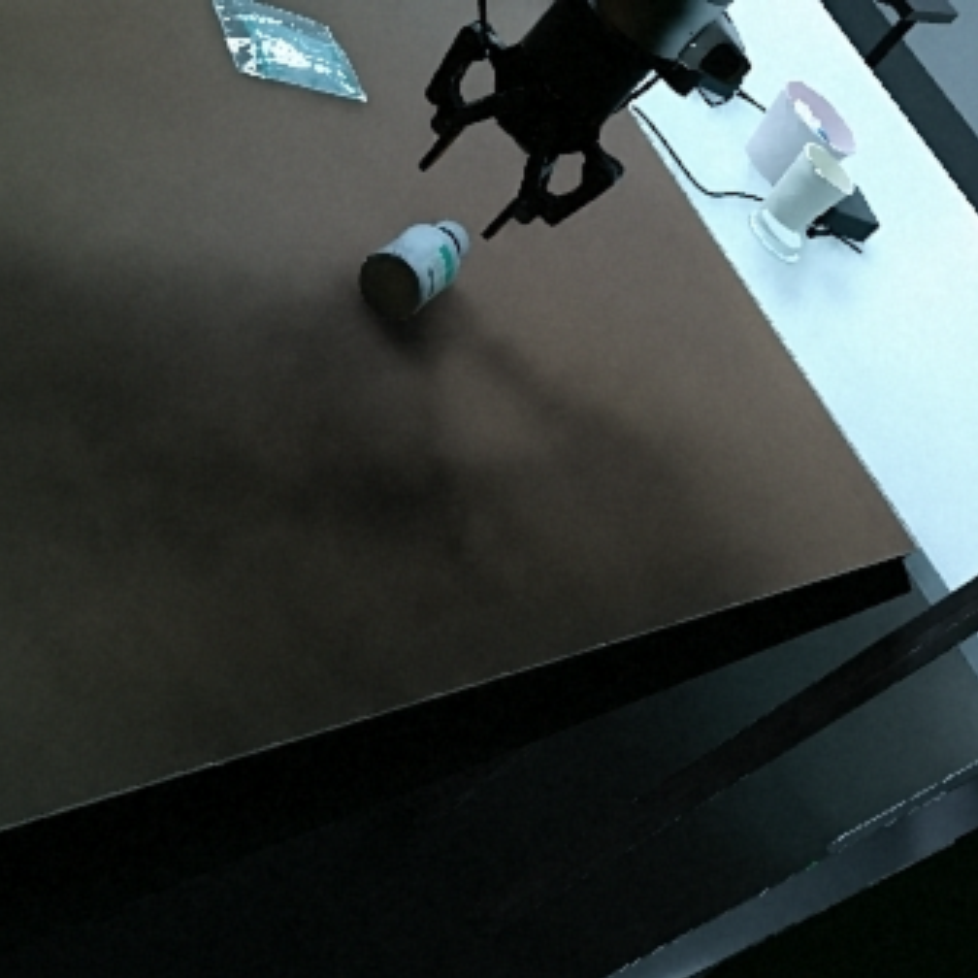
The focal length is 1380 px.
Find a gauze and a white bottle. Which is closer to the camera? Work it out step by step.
Gauze: pixel (280, 42), depth ≈ 104.1 cm
White bottle: pixel (406, 263), depth ≈ 90.8 cm
Compare the depths: 90.8 < 104.1
Answer: white bottle
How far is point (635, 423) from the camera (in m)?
1.062
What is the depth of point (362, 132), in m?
1.057
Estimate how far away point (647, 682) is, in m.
0.937
